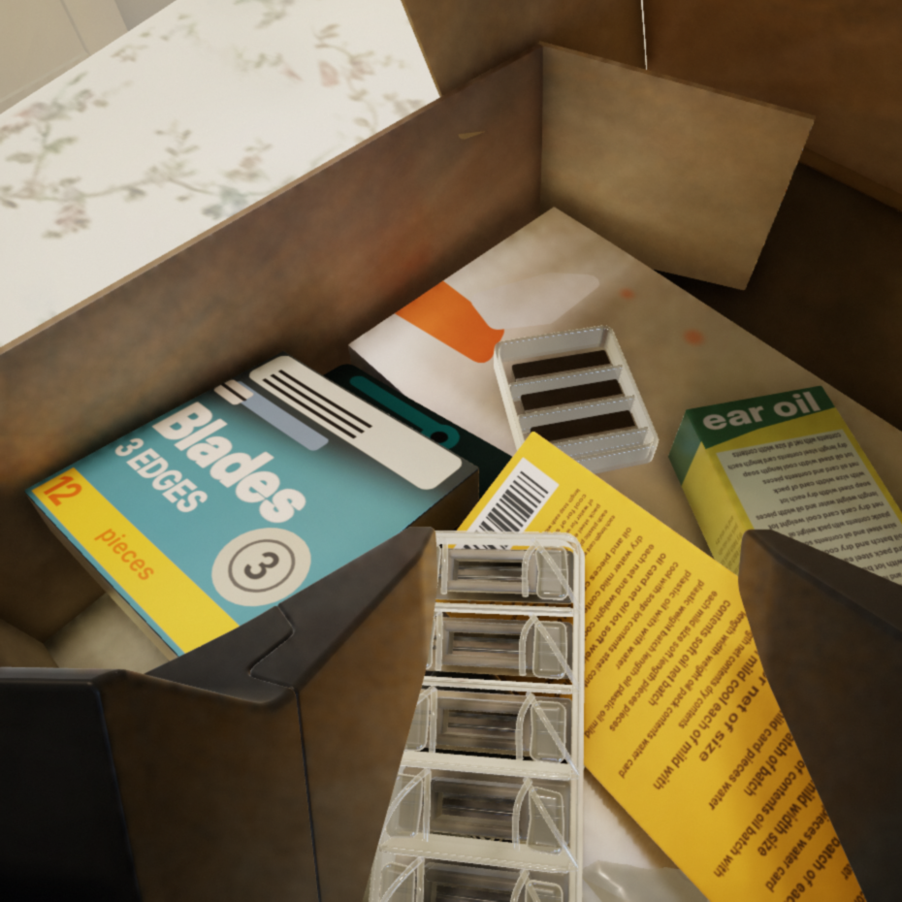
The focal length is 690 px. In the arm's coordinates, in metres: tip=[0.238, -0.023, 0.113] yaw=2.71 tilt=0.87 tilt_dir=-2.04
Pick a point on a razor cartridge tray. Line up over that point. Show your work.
Razor cartridge tray: pixel (415, 803)
Going straight down, the gripper lands at: (563, 632)
Error right in the image ≈ -0.029 m
Error up in the image ≈ -0.031 m
Image right, in the arm's axes = (cos(yaw), sin(yaw)) = (cos(2.71), sin(2.71)) = (-0.908, 0.418)
Image up, in the arm's axes = (-sin(yaw), cos(yaw)) = (-0.418, -0.908)
Move = error right · image right + error up · image up = -0.029 · (-0.908, 0.418) + (-0.031) · (-0.418, -0.908) = (0.039, 0.016) m
Goal = tip + move = (0.238, -0.023) + (0.039, 0.016) = (0.277, -0.007) m
Distance to move = √(0.039² + 0.016²) = 0.042 m
Lined up before moving (within 0.02 m)? 0.042 ≥ 0.02, so no
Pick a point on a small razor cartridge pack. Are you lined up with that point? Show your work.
Small razor cartridge pack: pixel (575, 425)
Going straight down, the gripper lands at: (563, 632)
Error right in the image ≈ 0.010 m
Error up in the image ≈ 0.077 m
Image right, in the arm's axes = (cos(yaw), sin(yaw)) = (cos(2.71), sin(2.71)) = (-0.908, 0.418)
Image up, in the arm's axes = (-sin(yaw), cos(yaw)) = (-0.418, -0.908)
Move = error right · image right + error up · image up = 0.010 · (-0.908, 0.418) + 0.077 · (-0.418, -0.908) = (-0.041, -0.066) m
Goal = tip + move = (0.238, -0.023) + (-0.041, -0.066) = (0.197, -0.089) m
Distance to move = √((-0.041)² + (-0.066)²) = 0.078 m
Lined up (within 0.02 m)? 0.078 ≥ 0.02, so no
